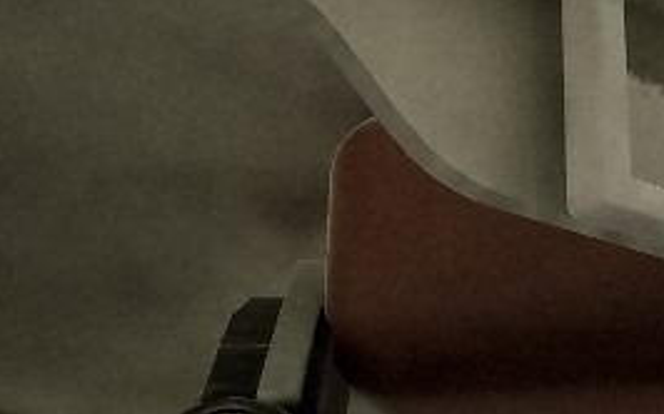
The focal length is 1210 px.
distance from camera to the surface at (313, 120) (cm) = 15.4
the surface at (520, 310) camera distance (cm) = 12.8
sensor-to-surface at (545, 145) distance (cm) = 5.2
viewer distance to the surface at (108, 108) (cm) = 15.4
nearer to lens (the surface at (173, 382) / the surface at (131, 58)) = surface at (131, 58)
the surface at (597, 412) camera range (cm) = 14.0
